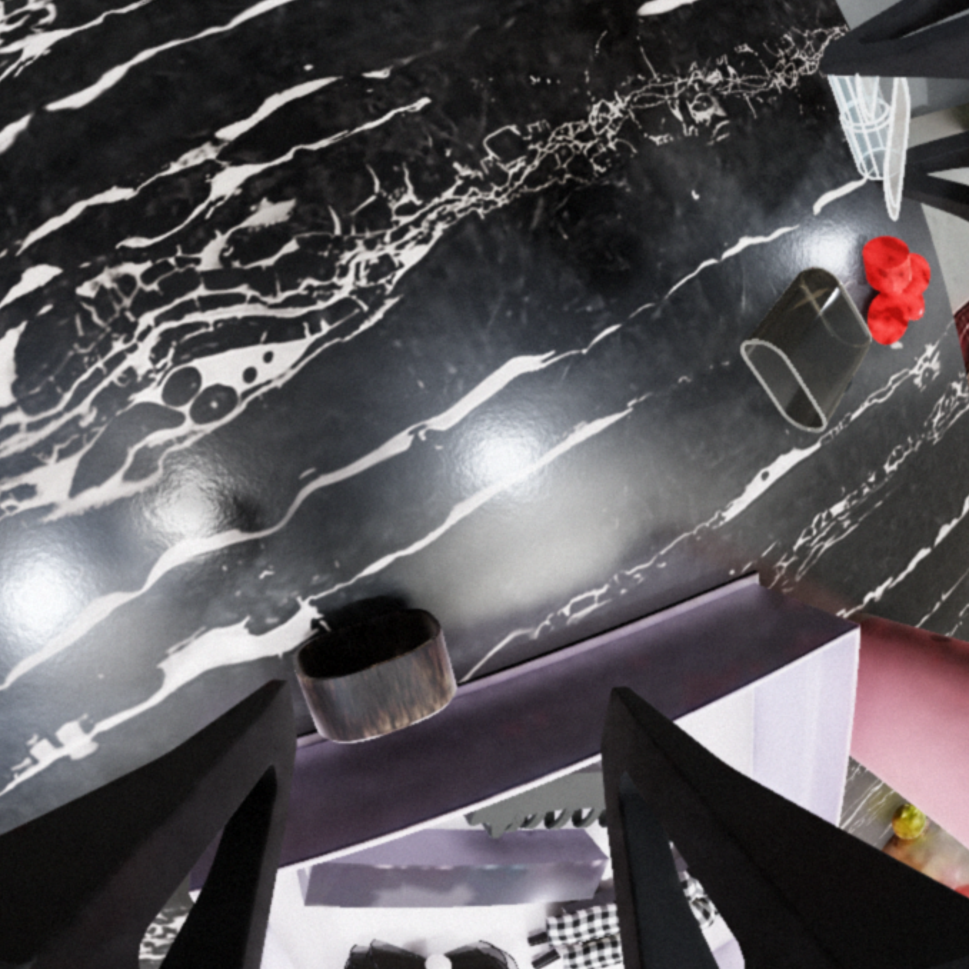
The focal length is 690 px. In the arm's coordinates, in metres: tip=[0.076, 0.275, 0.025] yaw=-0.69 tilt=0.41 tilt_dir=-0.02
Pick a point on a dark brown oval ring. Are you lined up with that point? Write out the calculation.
Dark brown oval ring: pixel (388, 663)
Going straight down, the gripper lands at: (346, 561)
Error right in the image ≈ 0.005 m
Error up in the image ≈ -0.019 m
Image right, in the arm's axes = (cos(yaw), sin(yaw)) = (cos(-0.69), sin(-0.69)) = (0.771, -0.637)
Image up, in the arm's axes = (-sin(yaw), cos(yaw)) = (0.637, 0.771)
Move = error right × image right + error up × image up = 0.005 × (0.771, -0.637) + (-0.019) × (0.637, 0.771) = (-0.008, -0.018) m
New position = tip + move = (0.076, 0.275) + (-0.008, -0.018) = (0.068, 0.257) m
Distance to move = √((-0.008)² + (-0.018)²) = 0.01970 m
Lined up (within 0.02 m)? 0.01970 < 0.02, so yes
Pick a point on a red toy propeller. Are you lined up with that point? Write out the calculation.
Red toy propeller: pixel (898, 266)
Going straight down, the gripper lands at: (346, 561)
Error right in the image ≈ 0.216 m
Error up in the image ≈ 0.114 m
Image right, in the arm's axes = (cos(yaw), sin(yaw)) = (cos(-0.69), sin(-0.69)) = (0.771, -0.637)
Image up, in the arm's axes = (-sin(yaw), cos(yaw)) = (0.637, 0.771)
Move = error right × image right + error up × image up = 0.216 × (0.771, -0.637) + 0.114 × (0.637, 0.771) = (0.239, -0.050) m
New position = tip + move = (0.076, 0.275) + (0.239, -0.050) = (0.315, 0.225) m
Distance to move = √(0.239² + (-0.050)²) = 0.244 m
Lined up (within 0.02 m)? 0.244 ≥ 0.02, so no
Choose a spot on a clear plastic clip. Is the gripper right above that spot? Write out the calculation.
Clear plastic clip: pixel (889, 129)
Going straight down, the gripper lands at: (346, 561)
Error right in the image ≈ 0.160 m
Error up in the image ≈ 0.148 m
Image right, in the arm's axes = (cos(yaw), sin(yaw)) = (cos(-0.69), sin(-0.69)) = (0.771, -0.637)
Image up, in the arm's axes = (-sin(yaw), cos(yaw)) = (0.637, 0.771)
Move = error right × image right + error up × image up = 0.160 × (0.771, -0.637) + 0.148 × (0.637, 0.771) = (0.218, 0.012) m
New position = tip + move = (0.076, 0.275) + (0.218, 0.012) = (0.294, 0.287) m
Distance to move = √(0.218² + 0.012²) = 0.218 m
Lined up (within 0.02 m)? 0.218 ≥ 0.02, so no
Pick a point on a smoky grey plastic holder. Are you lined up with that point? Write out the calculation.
Smoky grey plastic holder: pixel (809, 363)
Going straight down, the gripper lands at: (346, 561)
Error right in the image ≈ 0.161 m
Error up in the image ≈ 0.068 m
Image right, in the arm's axes = (cos(yaw), sin(yaw)) = (cos(-0.69), sin(-0.69)) = (0.771, -0.637)
Image up, in the arm's axes = (-sin(yaw), cos(yaw)) = (0.637, 0.771)
Move = error right × image right + error up × image up = 0.161 × (0.771, -0.637) + 0.068 × (0.637, 0.771) = (0.167, -0.050) m
New position = tip + move = (0.076, 0.275) + (0.167, -0.050) = (0.243, 0.225) m
Distance to move = √(0.167² + (-0.050)²) = 0.174 m
Lined up (within 0.02 m)? 0.174 ≥ 0.02, so no
